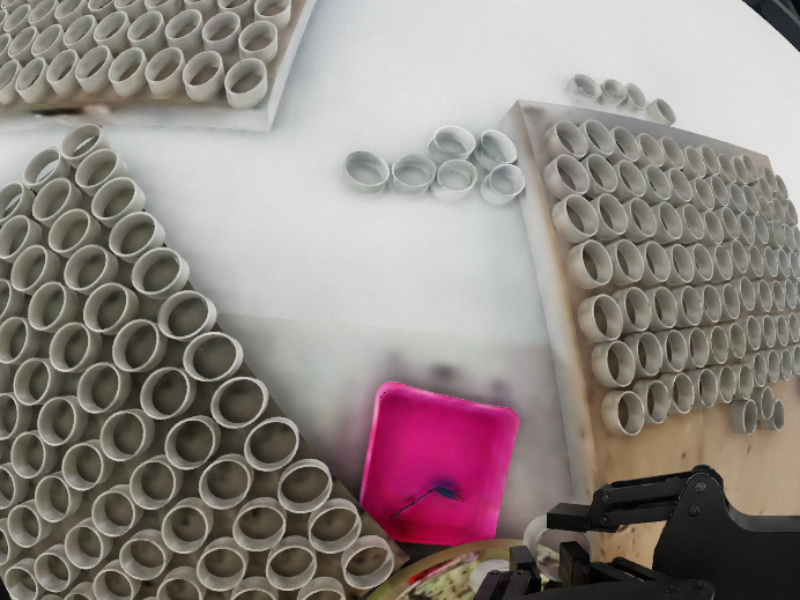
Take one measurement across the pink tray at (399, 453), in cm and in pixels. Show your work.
True size ≈ 10.3 cm
Edge pixels: (418, 543), (450, 396)
Size in the image = sqrt((450 - 418)^2 + (543 - 396)^2) = 150 px
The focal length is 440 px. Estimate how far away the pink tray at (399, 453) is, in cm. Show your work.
Depth = focal length * true size / size in the image = 440 * 10.3 / 150 = 30.2 cm
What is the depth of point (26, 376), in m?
0.195
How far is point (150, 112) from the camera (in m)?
0.244
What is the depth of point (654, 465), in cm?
32.6
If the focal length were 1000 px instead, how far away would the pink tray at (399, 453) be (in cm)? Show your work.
Depth = focal length * true size / size in the image = 1000 * 10.3 / 150 = 68.7 cm
